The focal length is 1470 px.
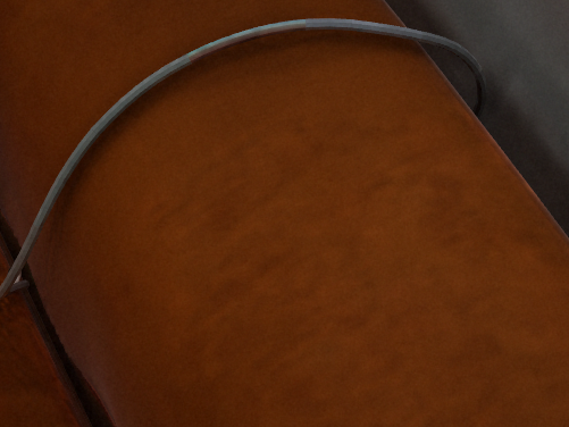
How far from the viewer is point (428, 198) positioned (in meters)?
0.61

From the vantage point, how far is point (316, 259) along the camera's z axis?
60.2 cm

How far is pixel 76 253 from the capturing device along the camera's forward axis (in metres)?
0.69

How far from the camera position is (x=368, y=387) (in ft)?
1.85

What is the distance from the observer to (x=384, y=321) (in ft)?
1.89

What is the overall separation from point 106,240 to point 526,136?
0.727 feet

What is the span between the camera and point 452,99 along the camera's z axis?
2.148 feet

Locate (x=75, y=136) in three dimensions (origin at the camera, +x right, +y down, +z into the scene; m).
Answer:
(-0.097, -0.036, 0.690)

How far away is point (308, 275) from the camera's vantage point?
1.963 feet

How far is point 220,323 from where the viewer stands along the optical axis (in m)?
0.60

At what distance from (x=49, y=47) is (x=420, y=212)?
218 millimetres

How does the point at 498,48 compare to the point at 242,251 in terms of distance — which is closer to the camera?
the point at 242,251

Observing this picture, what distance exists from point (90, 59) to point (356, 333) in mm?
209

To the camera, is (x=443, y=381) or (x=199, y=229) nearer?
(x=443, y=381)

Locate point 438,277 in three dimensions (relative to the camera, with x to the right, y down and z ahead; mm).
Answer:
(61, 26, 585)

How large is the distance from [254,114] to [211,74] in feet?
0.11
